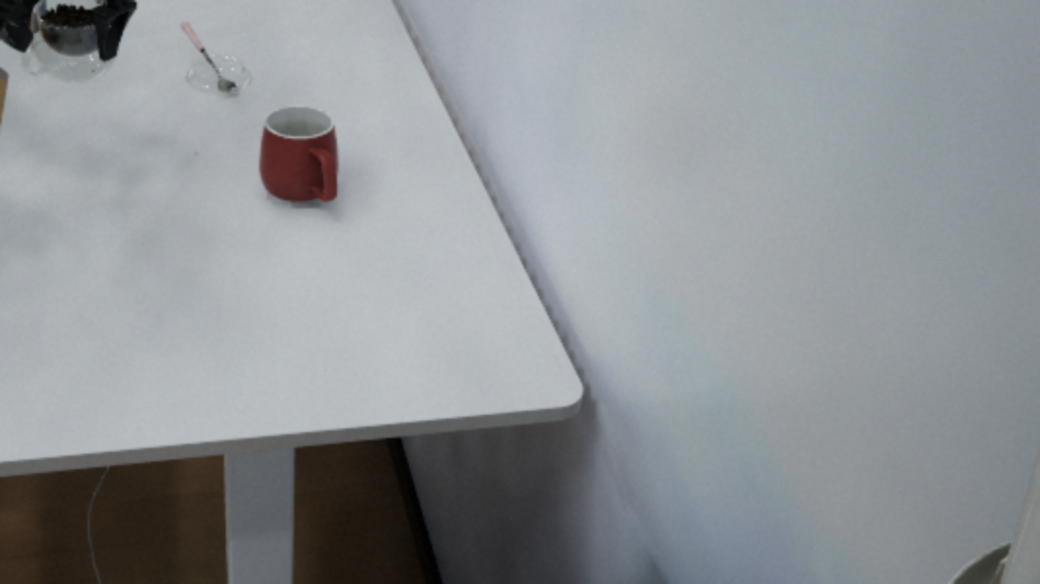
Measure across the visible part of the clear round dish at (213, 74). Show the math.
Actual size ≈ 8.7 cm
Edges: (186, 74), (251, 74)
Apparent size = 251 - 186 = 65 px
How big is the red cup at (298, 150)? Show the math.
Actual size ≈ 11.9 cm
Edges: (298, 105), (298, 201)
Apparent size = 201 - 105 = 96 px
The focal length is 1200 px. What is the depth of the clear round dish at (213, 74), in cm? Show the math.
Distance from the camera = focal length * actual size / apparent size = 1200 * 8.7 / 65 = 160.6 cm
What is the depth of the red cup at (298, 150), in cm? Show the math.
Distance from the camera = focal length * actual size / apparent size = 1200 * 11.9 / 96 = 148.8 cm
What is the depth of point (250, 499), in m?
1.258
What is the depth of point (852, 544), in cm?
74.2
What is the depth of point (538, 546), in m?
1.387
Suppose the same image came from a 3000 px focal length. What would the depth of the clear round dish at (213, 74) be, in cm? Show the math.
Distance from the camera = focal length * actual size / apparent size = 3000 * 8.7 / 65 = 401.5 cm
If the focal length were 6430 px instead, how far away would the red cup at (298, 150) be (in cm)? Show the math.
Distance from the camera = focal length * actual size / apparent size = 6430 * 11.9 / 96 = 797.1 cm
